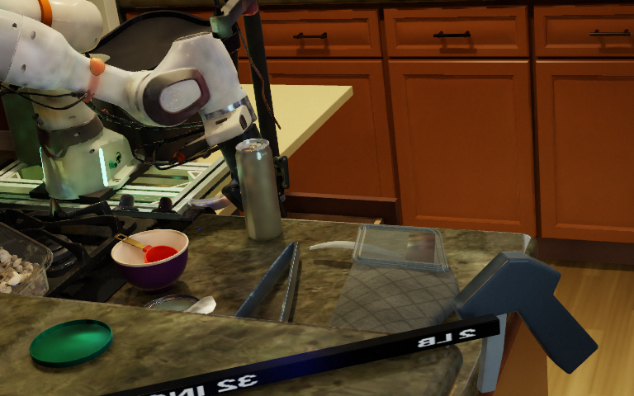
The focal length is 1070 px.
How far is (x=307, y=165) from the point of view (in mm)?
3529

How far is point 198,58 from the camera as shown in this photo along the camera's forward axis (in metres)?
1.76

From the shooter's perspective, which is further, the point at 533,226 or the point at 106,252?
the point at 533,226

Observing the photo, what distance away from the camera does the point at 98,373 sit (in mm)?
1064

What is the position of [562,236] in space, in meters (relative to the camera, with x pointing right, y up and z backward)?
(0.756, -0.118, -3.297)

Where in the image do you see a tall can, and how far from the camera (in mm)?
[261, 186], 1651 mm

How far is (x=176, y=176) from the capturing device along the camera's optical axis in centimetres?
222.0

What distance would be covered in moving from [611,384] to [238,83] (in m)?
1.49

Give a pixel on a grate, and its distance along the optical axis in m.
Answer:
(52,215), 1.750 m

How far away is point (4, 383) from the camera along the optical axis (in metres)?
1.07

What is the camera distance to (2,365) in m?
1.10

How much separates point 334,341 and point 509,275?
0.614 feet

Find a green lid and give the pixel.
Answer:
(96,338)

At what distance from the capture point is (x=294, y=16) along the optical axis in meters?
3.32

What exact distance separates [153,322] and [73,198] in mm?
1001

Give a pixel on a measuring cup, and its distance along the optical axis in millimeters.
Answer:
(151, 252), 1571 millimeters

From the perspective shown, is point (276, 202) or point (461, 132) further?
point (461, 132)

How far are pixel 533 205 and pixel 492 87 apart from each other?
39.9 cm

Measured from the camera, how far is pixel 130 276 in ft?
5.03

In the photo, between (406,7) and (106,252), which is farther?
(406,7)

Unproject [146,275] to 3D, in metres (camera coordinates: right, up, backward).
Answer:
(-0.243, -0.111, -1.525)
